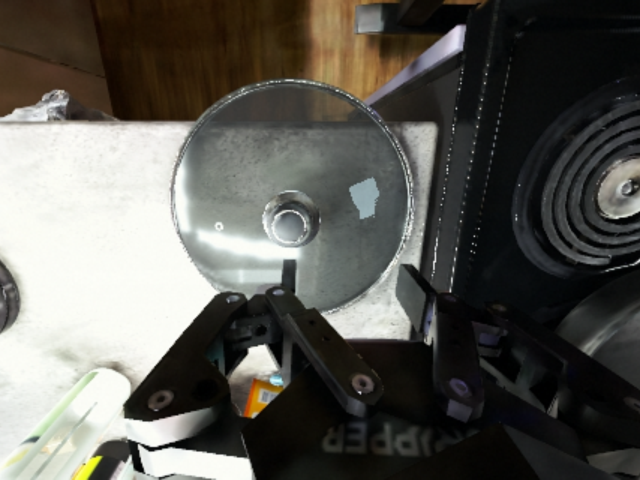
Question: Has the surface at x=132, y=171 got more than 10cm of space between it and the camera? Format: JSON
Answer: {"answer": true}

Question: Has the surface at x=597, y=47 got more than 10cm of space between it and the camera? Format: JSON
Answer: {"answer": true}

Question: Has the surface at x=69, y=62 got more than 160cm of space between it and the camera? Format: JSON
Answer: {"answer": false}

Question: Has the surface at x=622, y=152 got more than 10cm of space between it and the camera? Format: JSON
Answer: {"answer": true}

